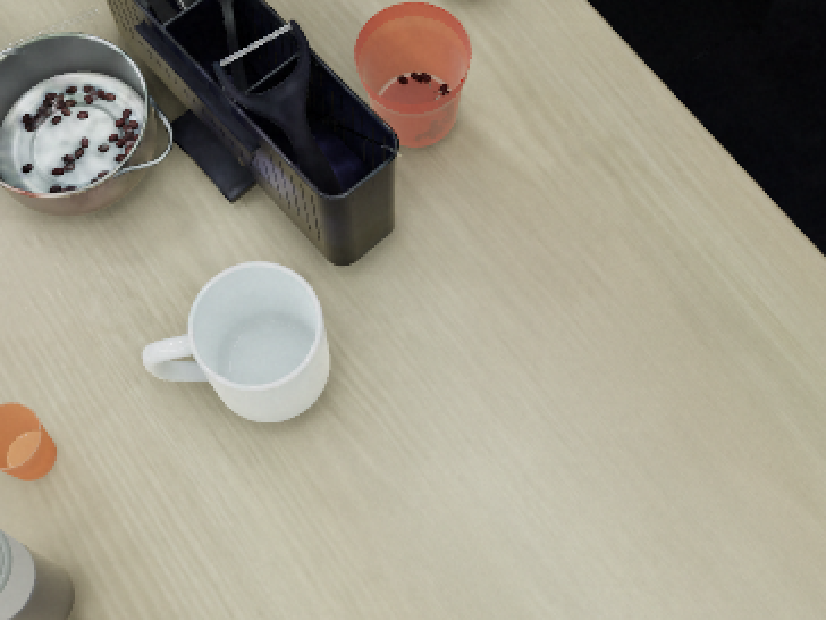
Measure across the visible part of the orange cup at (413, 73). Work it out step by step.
Real size ≈ 9.8 cm
Edge pixels: (413, 2), (413, 147)
Size in pixels = 147 - 2 = 145 px
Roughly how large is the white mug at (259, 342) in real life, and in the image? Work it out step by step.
Real size ≈ 8.1 cm
Edge pixels: (215, 390), (310, 288)
Size in pixels = √((310 - 215)² + (390 - 288)²) = 139 px
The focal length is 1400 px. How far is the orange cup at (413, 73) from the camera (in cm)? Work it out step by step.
Distance = focal length · real size / size in pixels = 1400 · 9.8 / 145 = 94.6 cm
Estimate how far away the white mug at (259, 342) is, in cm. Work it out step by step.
Distance = focal length · real size / size in pixels = 1400 · 8.1 / 139 = 81.6 cm
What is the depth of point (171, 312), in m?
0.91
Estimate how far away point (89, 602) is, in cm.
83.5
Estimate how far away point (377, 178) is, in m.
0.83
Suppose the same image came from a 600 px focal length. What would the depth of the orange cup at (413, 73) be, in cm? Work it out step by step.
Distance = focal length · real size / size in pixels = 600 · 9.8 / 145 = 40.6 cm
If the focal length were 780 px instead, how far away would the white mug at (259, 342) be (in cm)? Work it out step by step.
Distance = focal length · real size / size in pixels = 780 · 8.1 / 139 = 45.5 cm
